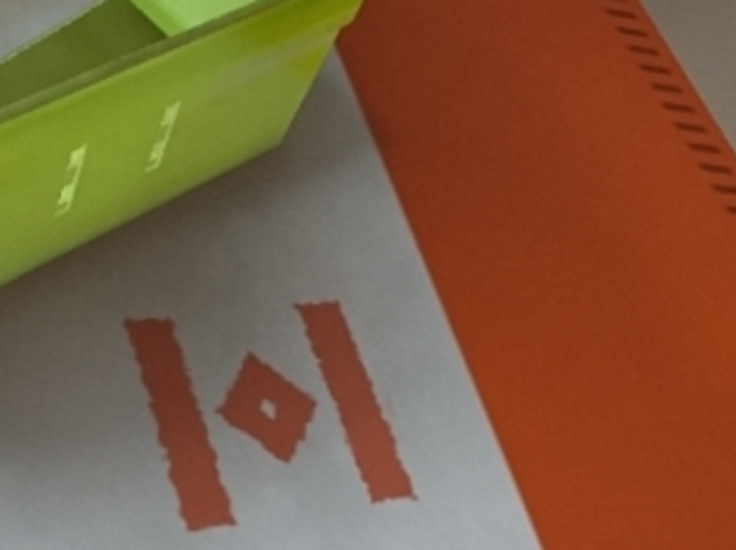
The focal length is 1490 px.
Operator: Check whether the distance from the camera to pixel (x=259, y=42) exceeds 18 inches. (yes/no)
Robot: No.
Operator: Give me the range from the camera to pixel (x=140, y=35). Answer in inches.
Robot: It's roughly 11.7 inches from the lens.
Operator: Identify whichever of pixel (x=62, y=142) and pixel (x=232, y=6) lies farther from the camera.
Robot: The farther one is pixel (x=232, y=6).
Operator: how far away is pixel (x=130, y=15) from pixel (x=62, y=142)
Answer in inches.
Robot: Roughly 3.1 inches in a straight line.
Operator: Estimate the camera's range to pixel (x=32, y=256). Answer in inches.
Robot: The depth is 9.9 inches.
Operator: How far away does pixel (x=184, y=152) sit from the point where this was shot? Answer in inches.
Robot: Pixel (x=184, y=152) sits about 10.4 inches away.
